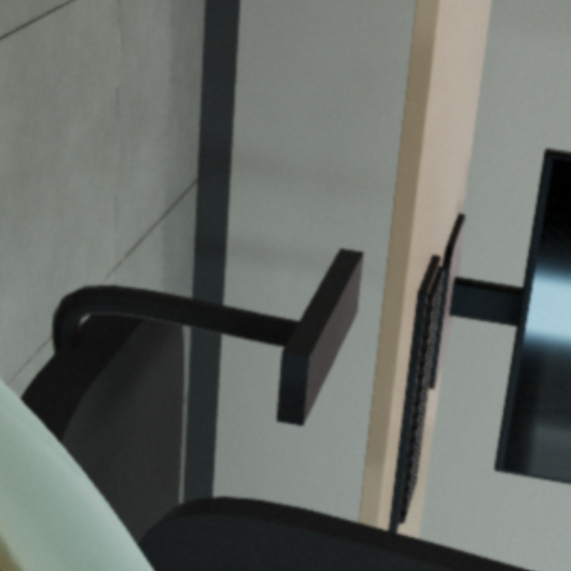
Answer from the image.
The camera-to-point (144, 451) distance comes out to 157 centimetres.
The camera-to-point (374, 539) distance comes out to 115 centimetres.
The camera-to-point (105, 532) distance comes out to 12 centimetres.
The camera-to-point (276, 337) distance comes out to 135 centimetres.
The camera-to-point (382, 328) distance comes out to 164 centimetres.
